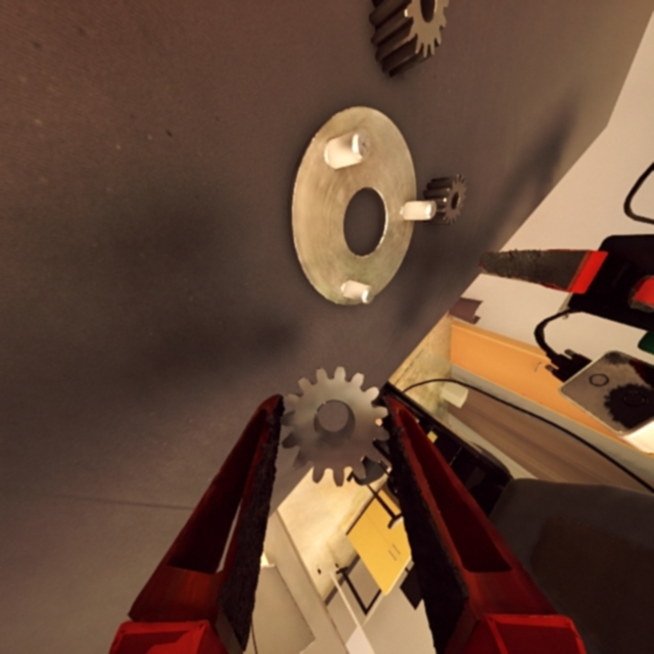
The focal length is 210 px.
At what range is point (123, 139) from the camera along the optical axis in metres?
0.09

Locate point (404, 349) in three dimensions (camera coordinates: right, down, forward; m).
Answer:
(0.118, 0.035, 0.319)

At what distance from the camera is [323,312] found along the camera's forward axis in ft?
0.62

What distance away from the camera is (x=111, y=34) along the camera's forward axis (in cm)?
7.5

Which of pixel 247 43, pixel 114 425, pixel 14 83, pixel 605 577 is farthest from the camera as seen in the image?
pixel 605 577

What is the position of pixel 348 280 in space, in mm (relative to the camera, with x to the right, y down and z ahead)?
(19, -40, 181)

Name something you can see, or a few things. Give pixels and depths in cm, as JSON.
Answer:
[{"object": "silver carrier plate", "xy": [334, 160], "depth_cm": 12.8}, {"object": "silver planetary gear", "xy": [398, 30], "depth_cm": 12.2}]

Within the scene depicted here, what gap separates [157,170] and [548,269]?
23.1cm

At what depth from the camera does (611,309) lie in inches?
5.27

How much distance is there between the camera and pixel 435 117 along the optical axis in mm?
185

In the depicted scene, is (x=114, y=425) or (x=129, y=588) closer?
(x=114, y=425)

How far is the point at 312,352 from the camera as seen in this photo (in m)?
0.20

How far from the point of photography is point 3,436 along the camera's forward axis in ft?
0.31

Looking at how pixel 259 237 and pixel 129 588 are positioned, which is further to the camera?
pixel 129 588

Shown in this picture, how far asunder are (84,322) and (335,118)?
0.17 meters

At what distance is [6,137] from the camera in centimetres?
7.1

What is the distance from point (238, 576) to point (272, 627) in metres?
1.84

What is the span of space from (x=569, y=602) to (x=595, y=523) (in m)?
0.10
